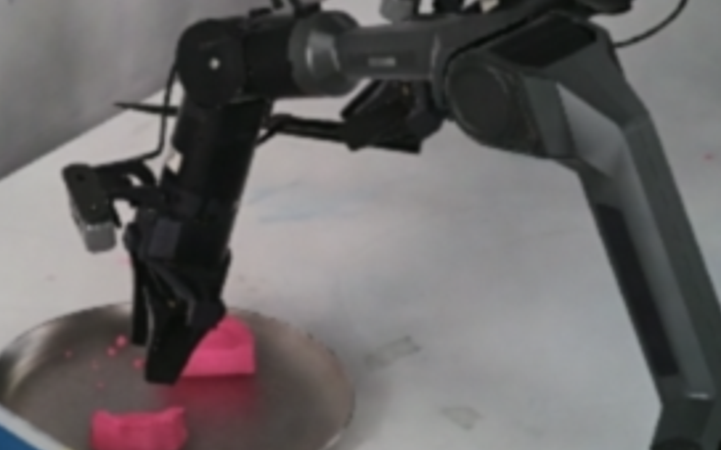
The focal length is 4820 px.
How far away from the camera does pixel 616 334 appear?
3.49 m

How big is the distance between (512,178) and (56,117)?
0.38m

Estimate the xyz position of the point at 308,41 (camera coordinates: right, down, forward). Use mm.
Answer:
(-33, -119, 3110)

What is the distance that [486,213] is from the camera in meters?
3.65

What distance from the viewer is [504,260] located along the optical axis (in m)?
3.58

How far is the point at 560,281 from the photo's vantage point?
3.56 meters

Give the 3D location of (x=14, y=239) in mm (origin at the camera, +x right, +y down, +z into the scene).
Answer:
(-258, 11, 3589)

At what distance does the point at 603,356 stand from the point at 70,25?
1.927 ft

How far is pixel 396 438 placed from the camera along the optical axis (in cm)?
335.6

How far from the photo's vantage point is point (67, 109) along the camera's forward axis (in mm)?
3836

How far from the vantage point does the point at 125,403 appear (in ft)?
11.10

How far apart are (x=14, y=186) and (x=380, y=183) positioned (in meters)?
0.28

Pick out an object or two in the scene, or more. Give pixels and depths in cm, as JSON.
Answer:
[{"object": "pink dough", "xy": [139, 432], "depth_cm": 330.7}]

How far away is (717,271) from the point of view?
11.735 ft
